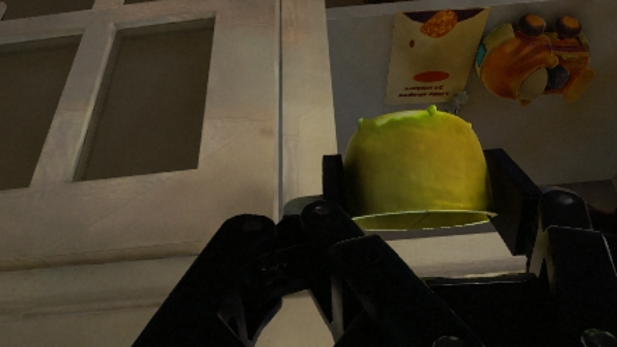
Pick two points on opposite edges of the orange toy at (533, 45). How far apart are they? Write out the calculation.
Actual span ≈ 8.9 cm
Opposite edges: (530, 14), (538, 96)
Span in pixels = √((538 − 530)² + (96 − 14)²) = 82 px
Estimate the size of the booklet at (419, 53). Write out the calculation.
Actual span ≈ 10.4 cm
Opposite edges: (390, 50), (472, 60)
Span in pixels = √((472 − 390)² + (60 − 50)²) = 83 px
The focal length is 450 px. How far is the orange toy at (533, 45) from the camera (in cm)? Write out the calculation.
Distance = focal length × actual span ÷ span in pixels = 450 × 8.9 ÷ 82 = 48.8 cm
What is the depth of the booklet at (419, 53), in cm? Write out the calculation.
Distance = focal length × actual span ÷ span in pixels = 450 × 10.4 ÷ 83 = 56.4 cm
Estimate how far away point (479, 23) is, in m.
0.506
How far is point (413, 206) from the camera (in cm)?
13.8
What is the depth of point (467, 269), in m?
0.306
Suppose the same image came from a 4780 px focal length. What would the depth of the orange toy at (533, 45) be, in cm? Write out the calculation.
Distance = focal length × actual span ÷ span in pixels = 4780 × 8.9 ÷ 82 = 518.8 cm
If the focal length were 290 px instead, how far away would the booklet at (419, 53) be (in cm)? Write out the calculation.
Distance = focal length × actual span ÷ span in pixels = 290 × 10.4 ÷ 83 = 36.3 cm
